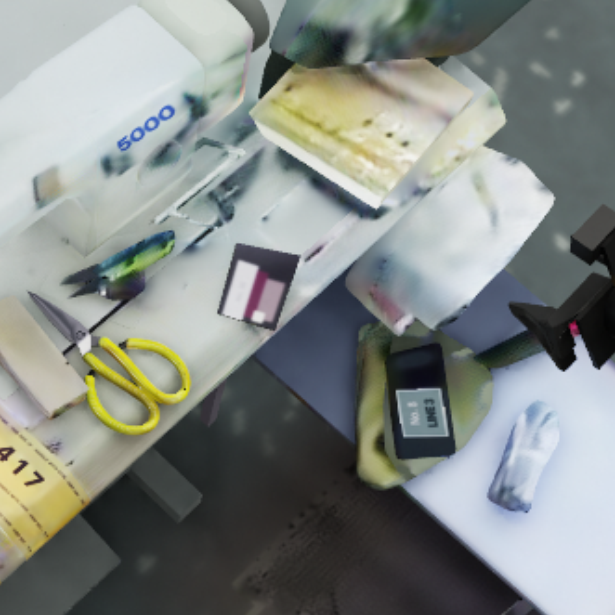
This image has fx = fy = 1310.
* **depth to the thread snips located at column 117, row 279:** 1.37 m
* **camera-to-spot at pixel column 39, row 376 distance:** 1.30 m
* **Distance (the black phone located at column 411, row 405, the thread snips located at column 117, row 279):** 0.45 m
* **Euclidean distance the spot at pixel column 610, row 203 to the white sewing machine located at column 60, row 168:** 1.54 m
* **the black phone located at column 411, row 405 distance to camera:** 1.64 m
